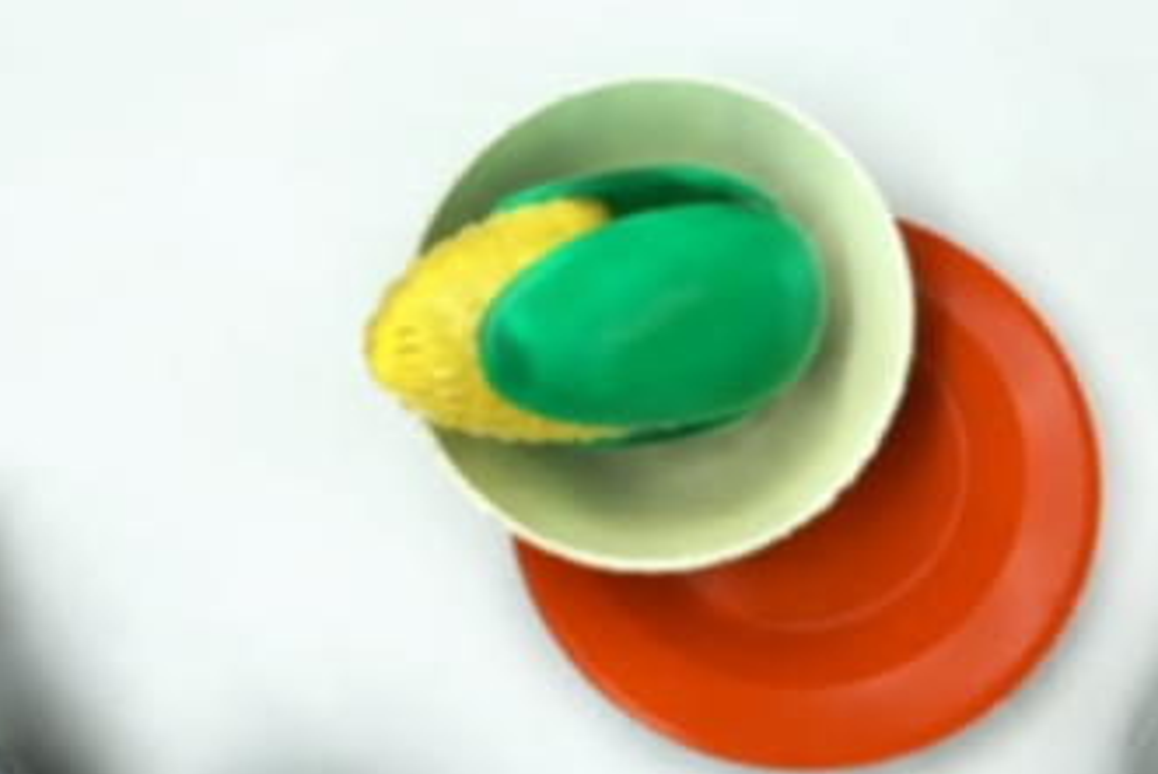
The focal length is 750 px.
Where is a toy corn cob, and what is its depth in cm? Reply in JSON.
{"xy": [551, 348], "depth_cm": 9.7}
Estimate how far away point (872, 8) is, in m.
0.183
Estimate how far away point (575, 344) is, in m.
0.098
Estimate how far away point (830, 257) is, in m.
0.138
